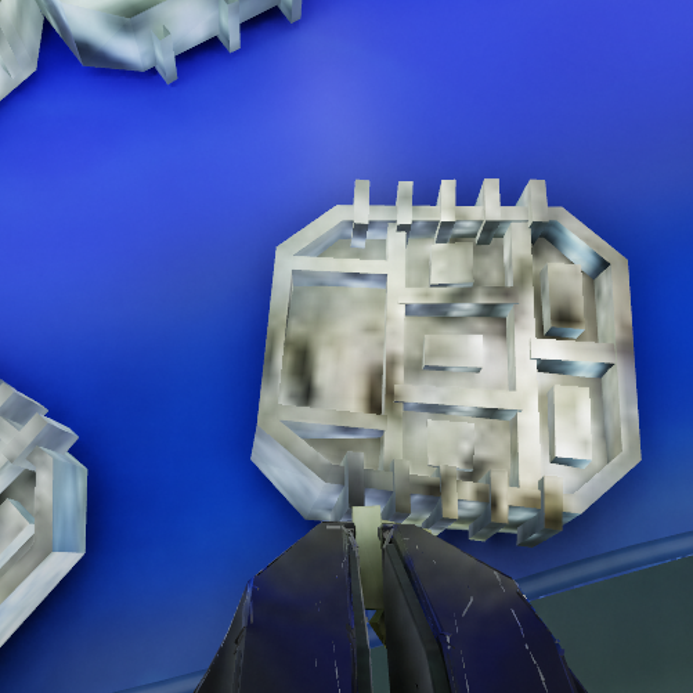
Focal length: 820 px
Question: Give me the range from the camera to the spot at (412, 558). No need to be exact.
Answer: 3 inches

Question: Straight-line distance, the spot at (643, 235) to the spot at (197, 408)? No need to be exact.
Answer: 3 inches

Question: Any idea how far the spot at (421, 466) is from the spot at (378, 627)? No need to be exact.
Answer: 1 inch

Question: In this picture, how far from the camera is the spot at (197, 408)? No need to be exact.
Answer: 5 inches

